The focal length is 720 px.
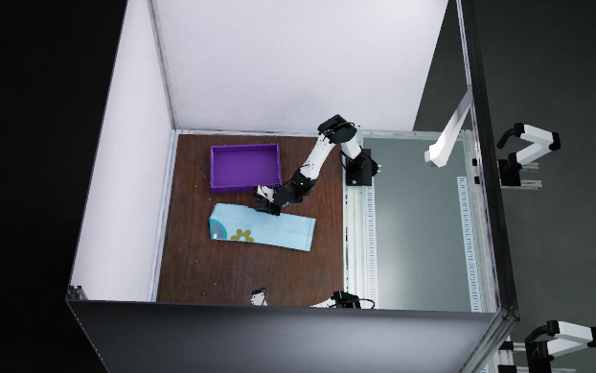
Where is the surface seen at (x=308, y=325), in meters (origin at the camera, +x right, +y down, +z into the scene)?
(0.025, 0.349, 1.817)

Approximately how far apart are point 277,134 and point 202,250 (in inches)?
25.32

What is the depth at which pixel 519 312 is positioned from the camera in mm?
3552

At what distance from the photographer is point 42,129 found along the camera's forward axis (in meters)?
4.046

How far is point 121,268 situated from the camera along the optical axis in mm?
2280

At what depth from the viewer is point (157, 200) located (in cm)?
289.2

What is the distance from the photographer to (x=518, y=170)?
2.993 m

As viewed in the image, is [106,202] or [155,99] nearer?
[106,202]

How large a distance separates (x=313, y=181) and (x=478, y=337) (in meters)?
1.052

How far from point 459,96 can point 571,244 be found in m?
1.077

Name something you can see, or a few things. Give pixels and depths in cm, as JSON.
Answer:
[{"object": "box", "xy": [259, 170], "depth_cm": 303.1}]

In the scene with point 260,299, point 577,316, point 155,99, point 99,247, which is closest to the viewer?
point 99,247

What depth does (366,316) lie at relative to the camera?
176.2 cm

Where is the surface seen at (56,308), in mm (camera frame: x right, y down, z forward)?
(-1171, 589, 3481)

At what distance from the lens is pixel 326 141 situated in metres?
2.646

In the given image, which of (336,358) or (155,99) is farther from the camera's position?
(155,99)

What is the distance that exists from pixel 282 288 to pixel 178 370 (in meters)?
0.697

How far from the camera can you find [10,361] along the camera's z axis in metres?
3.335
